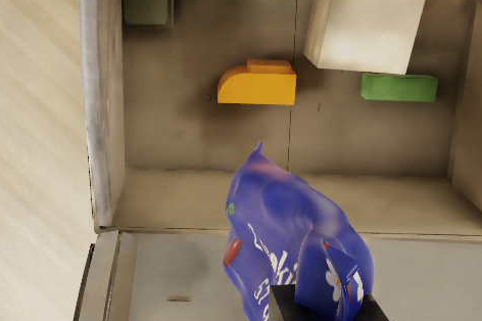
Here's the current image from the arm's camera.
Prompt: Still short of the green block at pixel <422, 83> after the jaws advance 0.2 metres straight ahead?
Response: Yes.

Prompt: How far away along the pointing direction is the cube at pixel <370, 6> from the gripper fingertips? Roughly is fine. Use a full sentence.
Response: Ignoring sideways offset, the cube at pixel <370, 6> is ahead of the fingertips along the tool axis by 0.20 metres.

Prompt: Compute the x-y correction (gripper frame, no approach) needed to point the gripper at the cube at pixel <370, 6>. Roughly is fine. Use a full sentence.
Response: To center the cube at pixel <370, 6> on the tool axis, the gripper moves 0.06 metres to the right and 0.09 metres up.

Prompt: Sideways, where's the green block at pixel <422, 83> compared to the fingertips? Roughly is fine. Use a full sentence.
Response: To line the gripper up with the green block at pixel <422, 83>, it needs to move 0.11 metres to the right.

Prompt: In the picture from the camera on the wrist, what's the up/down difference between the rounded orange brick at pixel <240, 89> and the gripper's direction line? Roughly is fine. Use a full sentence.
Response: Relative to where the jaws point in the wrist view, the rounded orange brick at pixel <240, 89> is 0.04 metres up.

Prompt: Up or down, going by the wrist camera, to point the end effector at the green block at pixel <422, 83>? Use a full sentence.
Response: Judging by the wrist camera, the tool tip reaches alignment with the green block at pixel <422, 83> by moving up.

